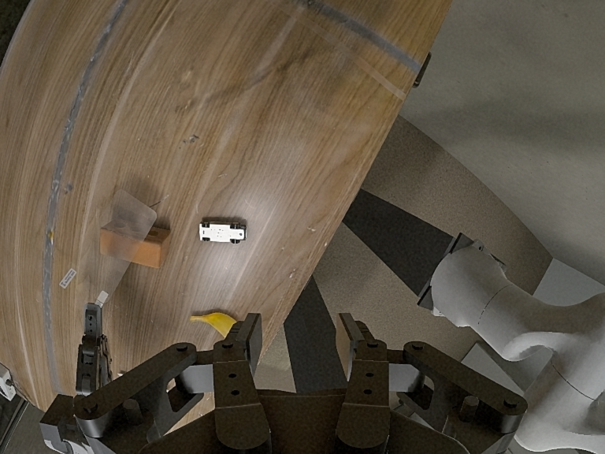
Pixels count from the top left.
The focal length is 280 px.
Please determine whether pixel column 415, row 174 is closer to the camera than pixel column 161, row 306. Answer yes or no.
no
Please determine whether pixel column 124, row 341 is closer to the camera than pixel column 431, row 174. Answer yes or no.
yes
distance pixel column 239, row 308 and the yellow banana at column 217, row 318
43 millimeters
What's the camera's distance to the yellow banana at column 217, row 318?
426 millimeters
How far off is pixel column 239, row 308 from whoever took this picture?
453 millimeters
